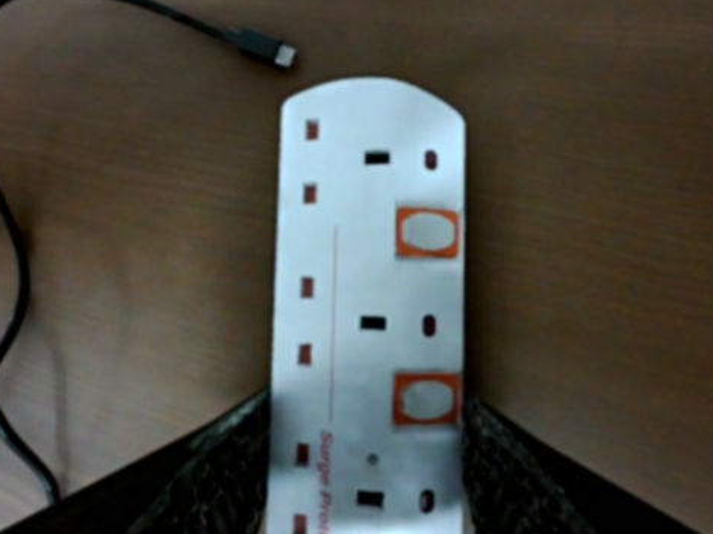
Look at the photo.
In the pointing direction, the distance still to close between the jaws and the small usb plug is 2.6 inches.
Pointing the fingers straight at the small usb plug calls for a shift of 1.9 inches left and 5.3 inches up.
